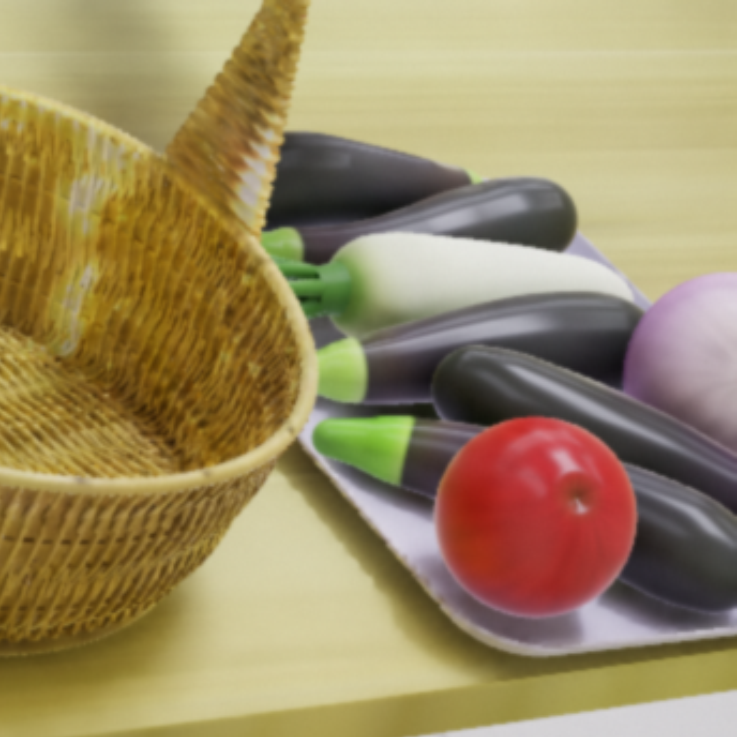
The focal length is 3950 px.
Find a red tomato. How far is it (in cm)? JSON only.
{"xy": [564, 510], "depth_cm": 134.0}
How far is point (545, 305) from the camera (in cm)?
149.7
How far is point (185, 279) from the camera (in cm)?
140.8
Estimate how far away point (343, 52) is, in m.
1.750
